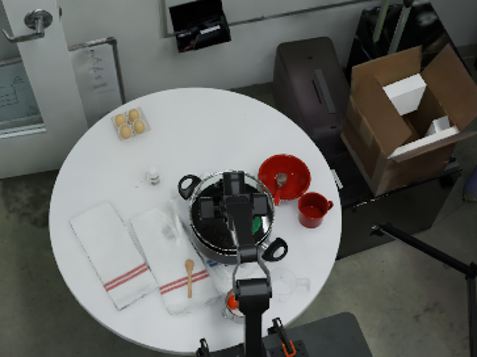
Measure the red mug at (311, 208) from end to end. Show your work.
True size ≈ 10.6 cm
Opposite edges: (302, 224), (321, 194)
Size in the image = √((321 − 302)² + (224 − 194)²) = 36 px
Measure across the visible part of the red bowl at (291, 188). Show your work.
True size ≈ 15.2 cm
Opposite edges: (270, 156), (300, 195)
Size in the image = √((300 − 270)² + (195 − 156)²) = 49 px
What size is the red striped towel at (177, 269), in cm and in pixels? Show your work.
True size ≈ 34.4 cm
Opposite edges: (148, 211), (198, 310)
Size in the image = √((198 − 148)² + (310 − 211)²) = 111 px
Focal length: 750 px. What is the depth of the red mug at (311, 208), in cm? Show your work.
Depth = focal length × true size ÷ size in the image = 750 × 10.6 ÷ 36 = 220.8 cm
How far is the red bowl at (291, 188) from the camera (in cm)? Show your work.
Depth = focal length × true size ÷ size in the image = 750 × 15.2 ÷ 49 = 232.7 cm
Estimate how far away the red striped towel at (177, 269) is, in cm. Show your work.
Depth = focal length × true size ÷ size in the image = 750 × 34.4 ÷ 111 = 232.4 cm
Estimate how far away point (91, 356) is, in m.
2.77
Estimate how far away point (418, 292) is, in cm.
282.6
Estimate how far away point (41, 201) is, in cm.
315.6
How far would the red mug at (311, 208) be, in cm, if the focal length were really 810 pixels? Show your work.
Depth = focal length × true size ÷ size in the image = 810 × 10.6 ÷ 36 = 238.5 cm
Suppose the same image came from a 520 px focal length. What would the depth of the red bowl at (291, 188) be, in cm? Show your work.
Depth = focal length × true size ÷ size in the image = 520 × 15.2 ÷ 49 = 161.3 cm
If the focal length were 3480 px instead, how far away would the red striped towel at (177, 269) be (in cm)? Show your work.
Depth = focal length × true size ÷ size in the image = 3480 × 34.4 ÷ 111 = 1078.5 cm
